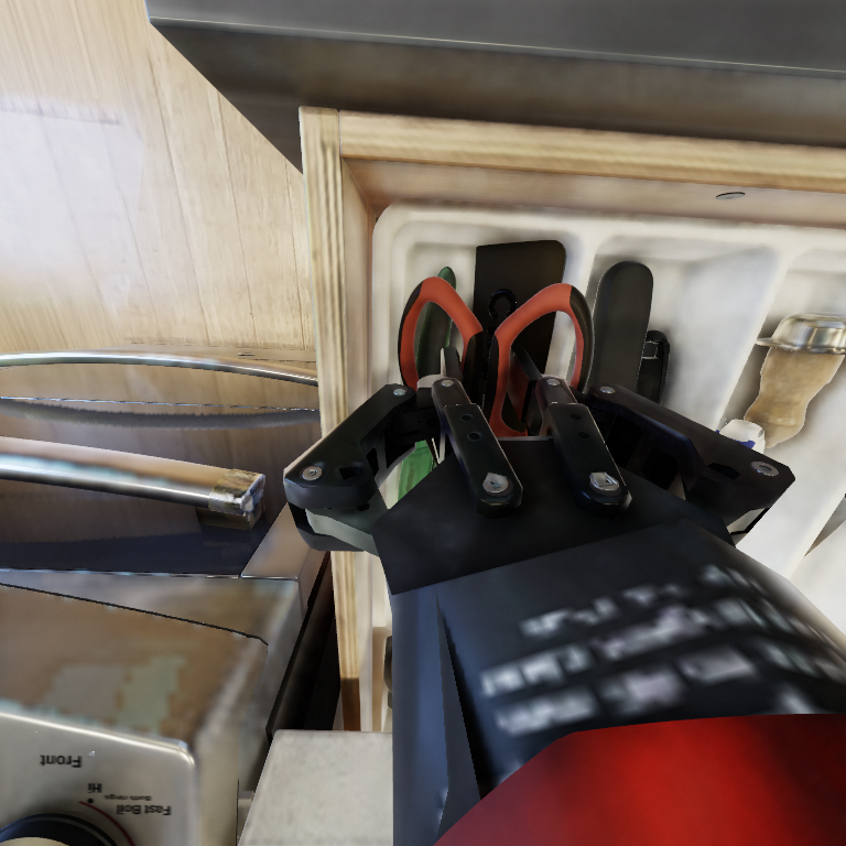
Prompt: Distance the end effector must still advance to draw even with the spot at pixel x=800, y=442? I need it in mm.
Response: 10mm.

Prompt: Along the gripper's pointing direction, how far is the fingertip plane from the spot at pixel x=704, y=317? I need it in mm.
Response: 28mm.

Prompt: What side-to-side motion aligns the claw with the spot at pixel x=619, y=262? I need it in mm.
Response: Right: 80mm.

Prompt: Is the spot at pixel x=800, y=442 right of the gripper or left of it?
Response: Right.

